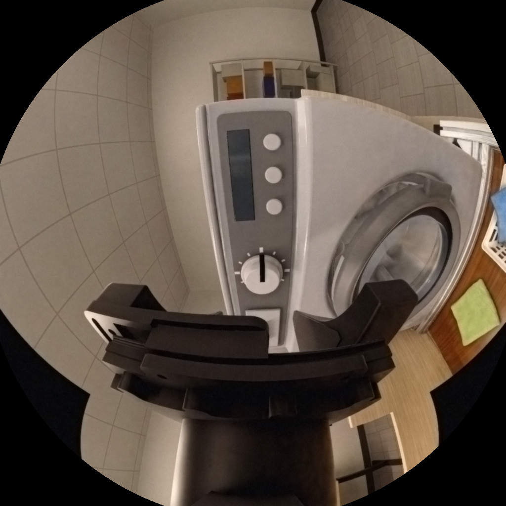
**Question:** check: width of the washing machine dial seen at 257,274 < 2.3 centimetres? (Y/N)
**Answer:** N

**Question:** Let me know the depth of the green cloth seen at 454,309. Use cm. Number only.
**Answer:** 21.0

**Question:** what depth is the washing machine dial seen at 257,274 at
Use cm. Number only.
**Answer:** 19.8

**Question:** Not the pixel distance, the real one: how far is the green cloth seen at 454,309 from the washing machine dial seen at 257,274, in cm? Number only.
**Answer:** 43.7

